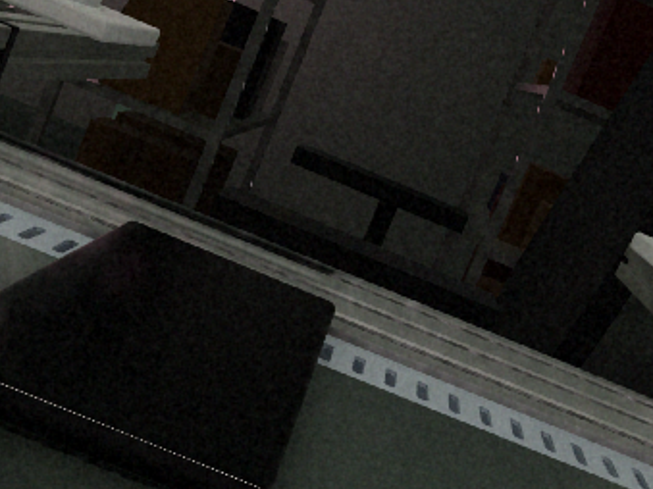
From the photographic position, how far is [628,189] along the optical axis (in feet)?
3.55

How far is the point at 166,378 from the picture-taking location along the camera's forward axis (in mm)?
238

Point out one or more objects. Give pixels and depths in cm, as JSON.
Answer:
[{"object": "black rectangular slab", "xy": [151, 353], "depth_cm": 24.9}]

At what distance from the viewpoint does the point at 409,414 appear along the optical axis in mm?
304

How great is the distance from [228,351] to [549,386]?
0.17 meters

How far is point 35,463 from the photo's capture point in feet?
0.65

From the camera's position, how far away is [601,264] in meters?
1.02

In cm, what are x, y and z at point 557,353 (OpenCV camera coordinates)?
(22.2, 10.5, 100.5)

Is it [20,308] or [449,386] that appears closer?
[20,308]

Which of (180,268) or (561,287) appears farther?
(561,287)

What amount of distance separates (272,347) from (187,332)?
0.03m

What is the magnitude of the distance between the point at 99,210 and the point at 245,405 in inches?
6.52

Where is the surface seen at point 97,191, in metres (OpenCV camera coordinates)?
(-0.087, -0.020, 0.413)

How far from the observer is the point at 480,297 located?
3.034 ft

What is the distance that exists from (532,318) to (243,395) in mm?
956

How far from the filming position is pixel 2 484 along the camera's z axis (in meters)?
0.19

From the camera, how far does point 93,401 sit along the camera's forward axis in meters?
0.21

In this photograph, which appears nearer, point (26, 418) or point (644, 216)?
point (26, 418)
